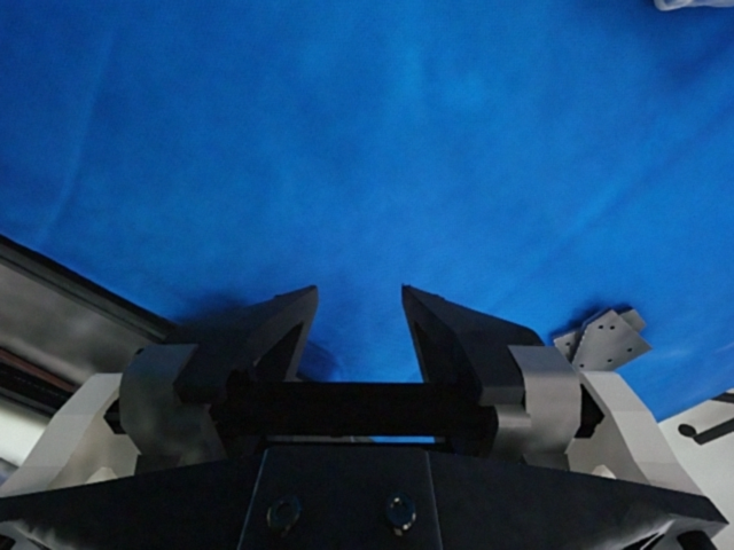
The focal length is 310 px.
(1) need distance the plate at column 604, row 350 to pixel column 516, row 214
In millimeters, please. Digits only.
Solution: 139
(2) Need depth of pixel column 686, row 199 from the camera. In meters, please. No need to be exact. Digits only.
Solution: 0.20
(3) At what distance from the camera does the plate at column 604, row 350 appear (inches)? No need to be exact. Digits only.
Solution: 10
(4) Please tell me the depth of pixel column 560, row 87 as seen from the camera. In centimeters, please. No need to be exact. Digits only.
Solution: 17
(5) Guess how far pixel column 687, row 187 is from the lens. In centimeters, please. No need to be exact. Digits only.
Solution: 20
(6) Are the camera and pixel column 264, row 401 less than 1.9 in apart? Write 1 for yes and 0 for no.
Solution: 0
